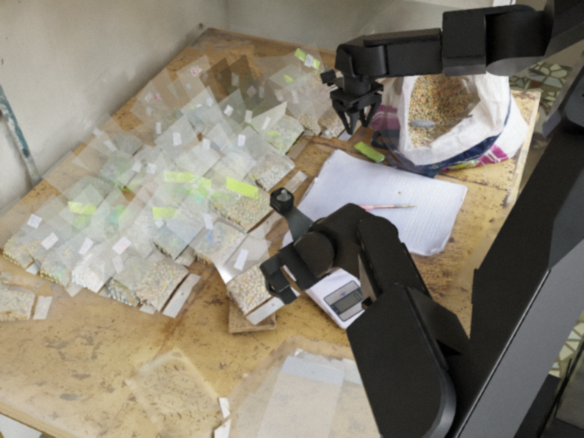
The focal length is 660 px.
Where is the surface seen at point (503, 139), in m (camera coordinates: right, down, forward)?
(0.452, -0.170, 1.422)

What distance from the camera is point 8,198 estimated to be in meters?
1.445

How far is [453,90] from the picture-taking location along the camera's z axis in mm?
1541

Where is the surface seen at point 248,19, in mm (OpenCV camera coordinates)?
(-142, -649, 2158)

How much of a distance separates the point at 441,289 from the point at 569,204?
0.615 meters

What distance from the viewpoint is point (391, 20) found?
1.956 metres

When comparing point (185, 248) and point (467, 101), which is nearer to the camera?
point (185, 248)

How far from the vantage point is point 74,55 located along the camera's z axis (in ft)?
4.992

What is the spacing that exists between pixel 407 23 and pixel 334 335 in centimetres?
116.7

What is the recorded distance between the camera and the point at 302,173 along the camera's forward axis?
4.646 ft

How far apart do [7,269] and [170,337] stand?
0.357 metres

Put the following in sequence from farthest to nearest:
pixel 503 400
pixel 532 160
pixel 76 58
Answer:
1. pixel 532 160
2. pixel 76 58
3. pixel 503 400

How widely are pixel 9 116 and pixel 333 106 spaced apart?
2.179ft

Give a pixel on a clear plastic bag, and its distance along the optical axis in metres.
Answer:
(306, 404), 0.975 metres

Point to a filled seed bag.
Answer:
(152,279)

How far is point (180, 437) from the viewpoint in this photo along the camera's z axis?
97.0cm

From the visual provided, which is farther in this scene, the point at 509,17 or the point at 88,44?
the point at 88,44

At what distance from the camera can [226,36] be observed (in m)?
1.881

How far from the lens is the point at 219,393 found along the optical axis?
102.4 centimetres
